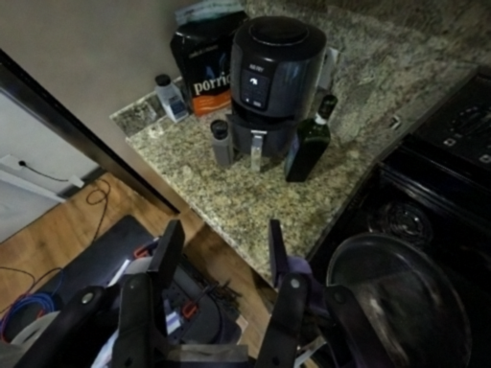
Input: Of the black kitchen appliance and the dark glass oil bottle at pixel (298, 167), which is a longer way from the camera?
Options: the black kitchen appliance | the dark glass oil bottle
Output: the dark glass oil bottle
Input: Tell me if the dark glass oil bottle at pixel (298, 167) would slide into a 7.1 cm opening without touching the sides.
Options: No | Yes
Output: No
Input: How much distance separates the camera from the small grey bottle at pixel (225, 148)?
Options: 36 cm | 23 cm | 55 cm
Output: 55 cm
